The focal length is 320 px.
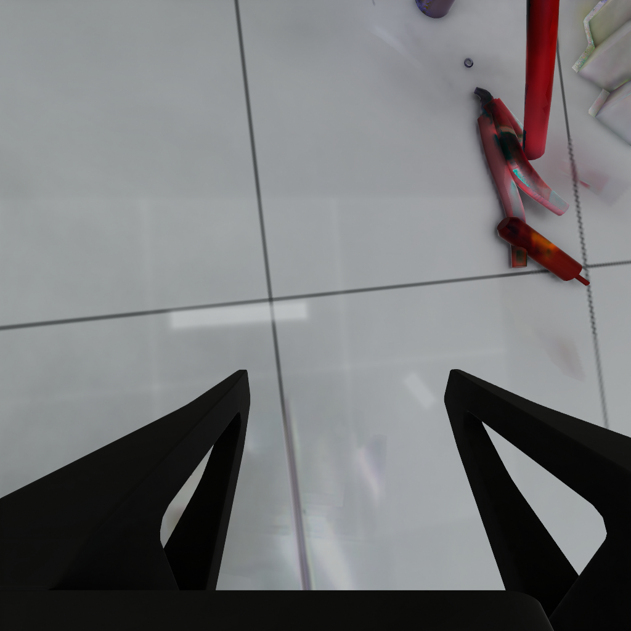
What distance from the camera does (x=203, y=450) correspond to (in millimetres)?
72

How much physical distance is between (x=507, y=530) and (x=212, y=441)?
0.08 m

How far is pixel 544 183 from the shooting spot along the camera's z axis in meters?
0.38

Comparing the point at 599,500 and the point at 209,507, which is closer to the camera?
the point at 599,500

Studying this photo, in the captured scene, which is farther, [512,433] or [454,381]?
[454,381]

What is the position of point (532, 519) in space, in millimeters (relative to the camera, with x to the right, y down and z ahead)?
(57, 53, 85)

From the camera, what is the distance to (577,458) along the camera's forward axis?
0.197 feet

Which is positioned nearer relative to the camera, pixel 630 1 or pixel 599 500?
pixel 599 500

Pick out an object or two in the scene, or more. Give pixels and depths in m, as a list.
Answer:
- red handled pliers (492, 130): 0.389 m

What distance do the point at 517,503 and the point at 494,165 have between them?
41.7cm

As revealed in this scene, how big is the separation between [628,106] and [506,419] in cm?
55.9

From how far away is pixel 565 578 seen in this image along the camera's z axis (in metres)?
0.08

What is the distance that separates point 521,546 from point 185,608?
8.6cm

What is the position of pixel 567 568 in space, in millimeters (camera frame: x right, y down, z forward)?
(61, 61, 78)

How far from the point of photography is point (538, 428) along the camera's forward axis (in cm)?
7.0

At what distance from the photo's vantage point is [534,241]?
383 mm

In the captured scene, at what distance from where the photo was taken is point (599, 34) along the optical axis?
0.43 meters

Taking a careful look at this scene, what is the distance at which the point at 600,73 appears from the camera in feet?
1.40
